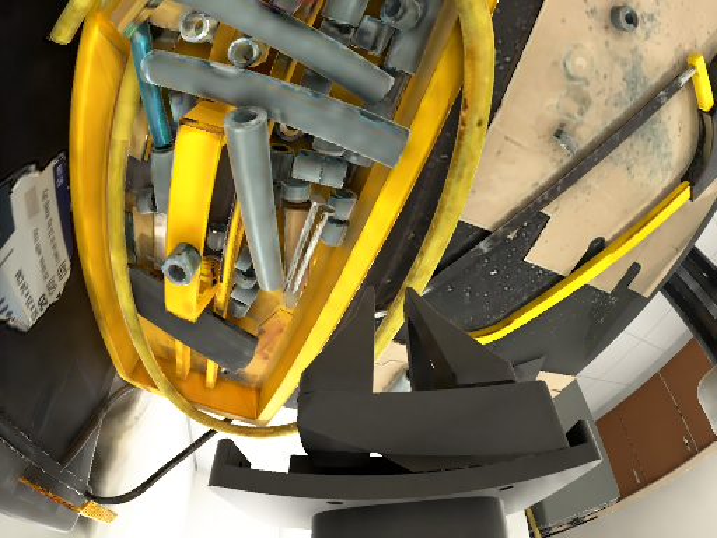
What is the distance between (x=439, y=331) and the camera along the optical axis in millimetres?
106

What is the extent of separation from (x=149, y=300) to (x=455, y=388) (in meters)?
0.26

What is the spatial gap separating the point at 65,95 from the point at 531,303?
0.40 metres

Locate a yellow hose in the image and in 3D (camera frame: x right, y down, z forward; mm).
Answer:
(481, 55), at (52, -90, 109)

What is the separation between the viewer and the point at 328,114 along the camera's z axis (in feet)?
0.42

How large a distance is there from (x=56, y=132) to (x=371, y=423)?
232 millimetres

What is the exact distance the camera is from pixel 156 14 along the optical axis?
4.65 inches

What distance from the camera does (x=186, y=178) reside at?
0.467 ft

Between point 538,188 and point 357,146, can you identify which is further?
point 538,188

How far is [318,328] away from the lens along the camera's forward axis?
22.8 centimetres

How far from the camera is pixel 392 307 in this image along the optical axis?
8.40 inches

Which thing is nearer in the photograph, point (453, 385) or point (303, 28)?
point (453, 385)

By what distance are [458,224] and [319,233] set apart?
10.1cm

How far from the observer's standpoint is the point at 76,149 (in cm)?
13.7

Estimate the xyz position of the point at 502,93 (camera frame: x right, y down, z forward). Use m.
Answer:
(0.090, -0.110, 0.168)

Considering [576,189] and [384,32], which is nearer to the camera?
[384,32]

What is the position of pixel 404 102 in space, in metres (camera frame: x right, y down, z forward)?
(0.026, -0.094, 0.165)

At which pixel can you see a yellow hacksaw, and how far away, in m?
[702,173], 0.161 m

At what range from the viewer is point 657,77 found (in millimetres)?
139
